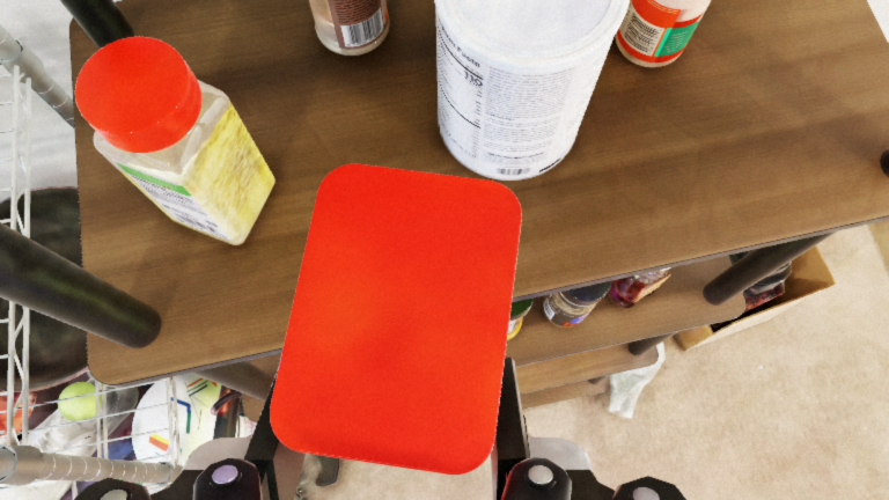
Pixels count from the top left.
Please estimate the fingertips' distance from the white round canister at pixel (x=501, y=144). 27.1 centimetres.
